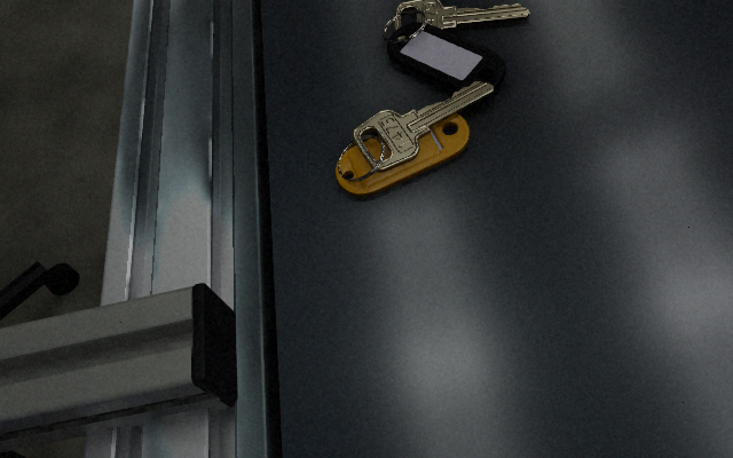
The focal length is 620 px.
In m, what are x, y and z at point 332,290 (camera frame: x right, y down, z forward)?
(-0.011, 0.020, 0.200)

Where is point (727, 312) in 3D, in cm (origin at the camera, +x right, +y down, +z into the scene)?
(10.0, 2.3, 17.3)

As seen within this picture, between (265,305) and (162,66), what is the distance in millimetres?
139

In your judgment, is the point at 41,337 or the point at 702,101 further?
the point at 702,101

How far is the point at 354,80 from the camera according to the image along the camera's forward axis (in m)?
0.242

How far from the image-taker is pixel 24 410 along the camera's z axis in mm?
174

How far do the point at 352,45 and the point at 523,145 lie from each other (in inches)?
3.34

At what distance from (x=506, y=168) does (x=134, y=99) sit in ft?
0.517

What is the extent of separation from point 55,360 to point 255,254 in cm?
6.9

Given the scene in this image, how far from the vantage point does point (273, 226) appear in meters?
0.217

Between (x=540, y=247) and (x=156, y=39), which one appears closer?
(x=540, y=247)

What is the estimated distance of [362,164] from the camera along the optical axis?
21.7 centimetres

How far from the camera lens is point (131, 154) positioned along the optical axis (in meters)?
0.247

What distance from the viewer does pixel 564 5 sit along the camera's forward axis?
240mm

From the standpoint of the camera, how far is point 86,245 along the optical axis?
47.61 inches

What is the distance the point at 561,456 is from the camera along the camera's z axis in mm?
164
